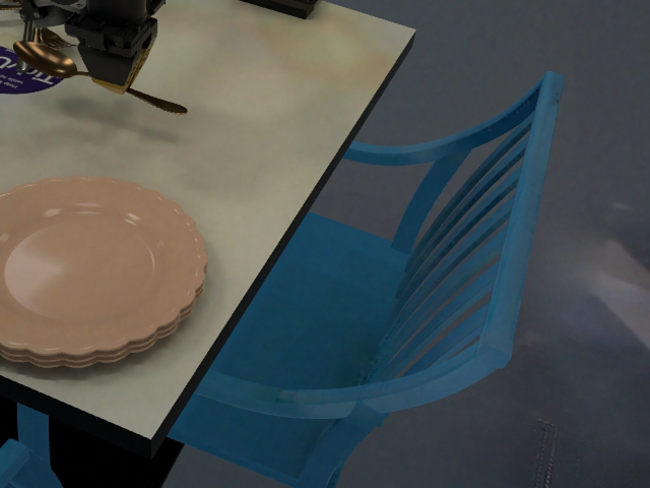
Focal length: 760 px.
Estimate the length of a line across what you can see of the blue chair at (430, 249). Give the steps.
Actual size ≈ 61.3 cm
Edge pixels: (283, 483), (538, 80)
Size in pixels = √((538 − 283)² + (483 − 80)²) = 477 px
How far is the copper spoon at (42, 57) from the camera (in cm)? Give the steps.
Actual size ≈ 7.5 cm
Edge pixels: (13, 43), (76, 75)
Size in pixels = √((76 − 13)² + (75 − 43)²) = 71 px
Distance from the camera = focal length × actual size / size in pixels = 760 × 7.5 / 71 = 80.3 cm
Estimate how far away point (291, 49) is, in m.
1.060
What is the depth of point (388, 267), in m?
1.193
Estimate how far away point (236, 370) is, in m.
1.003
